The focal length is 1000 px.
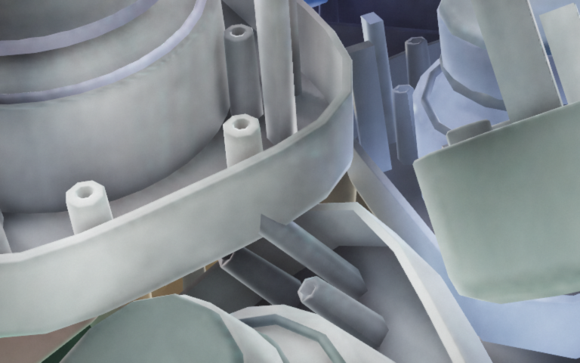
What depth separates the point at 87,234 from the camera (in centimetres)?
15.1

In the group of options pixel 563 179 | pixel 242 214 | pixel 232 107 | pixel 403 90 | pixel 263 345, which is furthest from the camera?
pixel 403 90

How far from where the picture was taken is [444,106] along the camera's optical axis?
213mm

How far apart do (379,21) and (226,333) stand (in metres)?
0.11

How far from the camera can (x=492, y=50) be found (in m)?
0.12

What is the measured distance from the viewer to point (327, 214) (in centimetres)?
18.6

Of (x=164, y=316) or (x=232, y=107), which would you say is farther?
(x=232, y=107)

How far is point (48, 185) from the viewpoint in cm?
17.5

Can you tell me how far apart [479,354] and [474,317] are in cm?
2.3

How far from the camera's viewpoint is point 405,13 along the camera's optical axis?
0.29 meters

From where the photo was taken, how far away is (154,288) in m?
0.17

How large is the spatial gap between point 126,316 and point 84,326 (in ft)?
0.23

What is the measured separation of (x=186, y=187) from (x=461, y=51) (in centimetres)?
6.9

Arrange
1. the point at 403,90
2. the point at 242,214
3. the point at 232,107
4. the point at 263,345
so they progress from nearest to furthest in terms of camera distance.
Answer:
the point at 263,345 → the point at 242,214 → the point at 232,107 → the point at 403,90

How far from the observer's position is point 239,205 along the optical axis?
0.16m

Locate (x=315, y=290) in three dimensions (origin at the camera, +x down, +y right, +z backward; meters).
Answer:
(0.018, 0.004, -0.169)

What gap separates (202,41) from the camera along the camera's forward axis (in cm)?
17.8

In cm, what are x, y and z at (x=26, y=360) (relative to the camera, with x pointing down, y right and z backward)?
(3.8, -5.6, -21.2)

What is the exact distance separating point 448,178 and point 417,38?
0.470 ft

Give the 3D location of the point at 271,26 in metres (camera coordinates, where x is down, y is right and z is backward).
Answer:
(-0.026, -0.003, -0.168)

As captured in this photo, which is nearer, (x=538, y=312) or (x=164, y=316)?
(x=164, y=316)

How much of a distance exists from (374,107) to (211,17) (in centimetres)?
6.0

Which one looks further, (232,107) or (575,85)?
(232,107)
